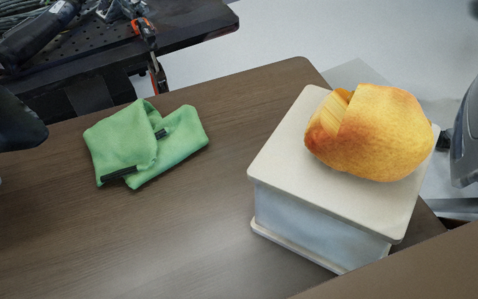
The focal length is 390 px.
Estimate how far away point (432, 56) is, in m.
1.765
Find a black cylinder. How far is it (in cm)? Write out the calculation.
Location: (17, 38)
Edges: (27, 18), (49, 42)
Apparent span = √((49 − 27)² + (42 − 18)²) = 33 px
True span ≈ 5.4 cm
Depth = focal length × true span / apparent span = 390 × 5.4 / 33 = 63.8 cm
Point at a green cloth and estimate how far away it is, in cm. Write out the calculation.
Location: (139, 152)
Edges: (94, 168), (196, 109)
Apparent span = √((196 − 94)² + (168 − 109)²) = 118 px
True span ≈ 15.6 cm
Depth = focal length × true span / apparent span = 390 × 15.6 / 118 = 51.6 cm
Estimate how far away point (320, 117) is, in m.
0.340
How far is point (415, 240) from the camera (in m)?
0.437
